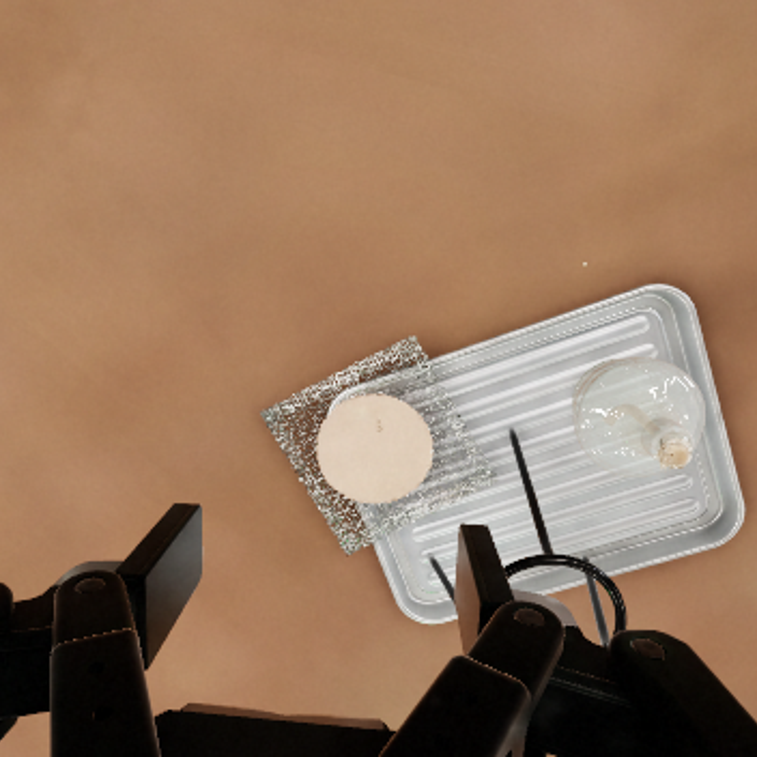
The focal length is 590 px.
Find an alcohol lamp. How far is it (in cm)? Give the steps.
Pixel: (659, 435)
Opposite edges: (574, 417), (705, 417)
Apparent span = 705 - 574 = 131 px
Actual span ≈ 7.7 cm
Depth = focal length * actual span / apparent span = 590 * 7.7 / 131 = 34.7 cm
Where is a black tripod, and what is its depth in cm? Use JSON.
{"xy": [622, 622], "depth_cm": 31.6}
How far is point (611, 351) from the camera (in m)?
0.408
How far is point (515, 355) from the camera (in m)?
0.414
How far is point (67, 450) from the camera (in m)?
0.458
